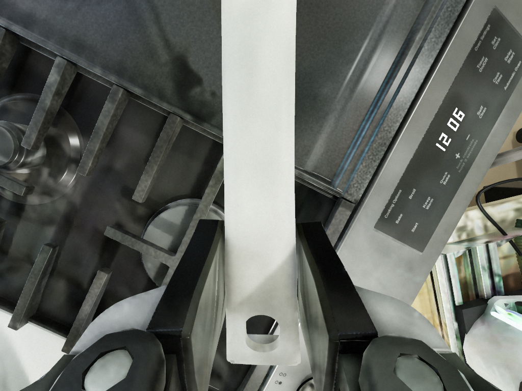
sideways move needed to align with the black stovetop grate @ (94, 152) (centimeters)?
Should be 16 centimeters to the left.
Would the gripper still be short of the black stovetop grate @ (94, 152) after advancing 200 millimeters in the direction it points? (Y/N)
N.
